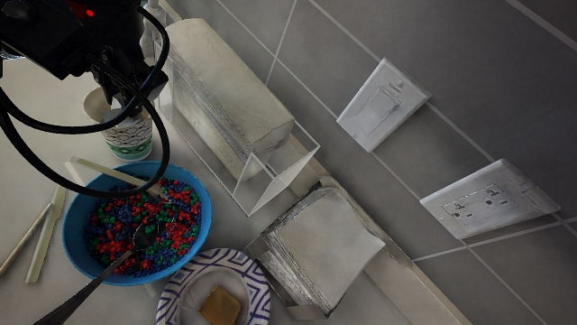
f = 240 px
Question: depth from camera for the clear paper towel dispenser at column 258, row 190
In cm, please.
Answer: 38 cm

Question: For my depth test, please say which of the blue bowl at column 124, row 279 and the brown square slab at column 219, row 303 is the farther object.
Answer: the brown square slab

Question: How far off is the spot at column 238, row 116 from whoever took this picture in cm?
Answer: 33 cm

Question: distance from camera to the metal spoon at column 143, row 243 in cm?
Answer: 34 cm

